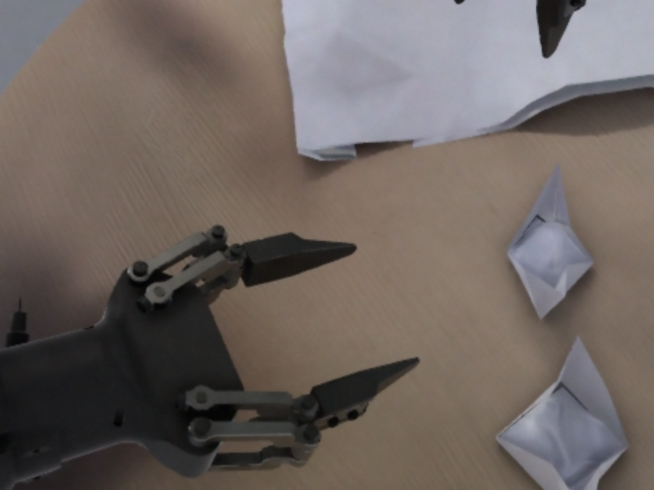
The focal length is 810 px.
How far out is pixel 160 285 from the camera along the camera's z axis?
35.6cm

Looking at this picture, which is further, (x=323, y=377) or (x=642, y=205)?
(x=642, y=205)

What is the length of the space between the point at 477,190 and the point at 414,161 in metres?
0.05

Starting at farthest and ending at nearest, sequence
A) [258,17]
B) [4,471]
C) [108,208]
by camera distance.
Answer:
[258,17] > [108,208] > [4,471]

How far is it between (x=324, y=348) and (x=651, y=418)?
0.20 metres

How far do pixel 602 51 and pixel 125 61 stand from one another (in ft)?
1.18

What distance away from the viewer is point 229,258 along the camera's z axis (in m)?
0.38

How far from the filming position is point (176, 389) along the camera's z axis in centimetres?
33.6

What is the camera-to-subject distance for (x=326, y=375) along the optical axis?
0.50 metres

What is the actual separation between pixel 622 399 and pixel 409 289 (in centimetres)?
14.4

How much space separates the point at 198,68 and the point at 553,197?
0.943 feet

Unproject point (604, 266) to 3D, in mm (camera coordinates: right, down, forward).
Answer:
(178, 14, 513)

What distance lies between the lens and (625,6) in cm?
60.2

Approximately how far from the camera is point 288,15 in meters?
0.63

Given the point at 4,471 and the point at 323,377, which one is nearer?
the point at 4,471

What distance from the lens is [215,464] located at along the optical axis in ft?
1.14

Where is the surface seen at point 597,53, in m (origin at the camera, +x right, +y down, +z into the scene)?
(0.194, -0.138, 0.569)

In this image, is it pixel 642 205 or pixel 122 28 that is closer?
pixel 642 205

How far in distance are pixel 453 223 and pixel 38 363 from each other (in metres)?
0.30

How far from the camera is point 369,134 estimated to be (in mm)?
569

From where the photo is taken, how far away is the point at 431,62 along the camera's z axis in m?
0.59

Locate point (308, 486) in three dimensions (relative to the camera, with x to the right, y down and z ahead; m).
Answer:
(-0.010, 0.137, 0.469)

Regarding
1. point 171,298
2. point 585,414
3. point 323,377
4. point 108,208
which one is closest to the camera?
point 171,298
